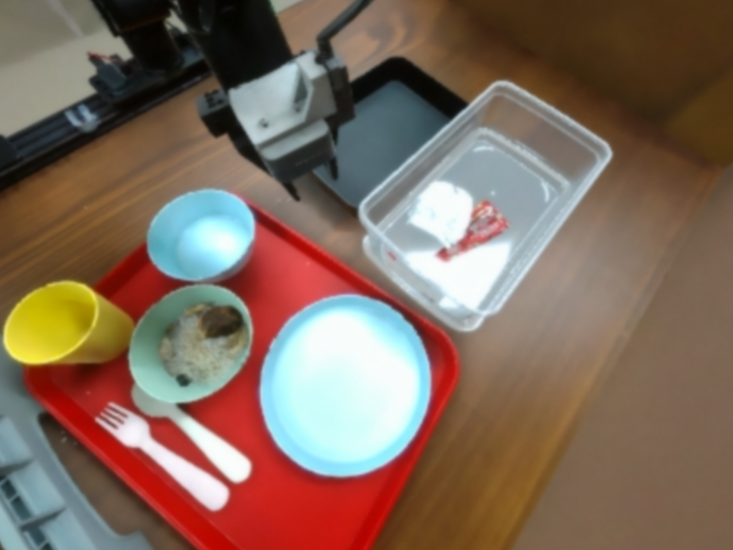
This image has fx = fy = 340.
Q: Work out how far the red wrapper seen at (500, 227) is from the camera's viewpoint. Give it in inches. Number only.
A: 18.9
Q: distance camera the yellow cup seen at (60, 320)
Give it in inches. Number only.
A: 15.5
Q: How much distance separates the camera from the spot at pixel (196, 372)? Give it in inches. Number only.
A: 16.1
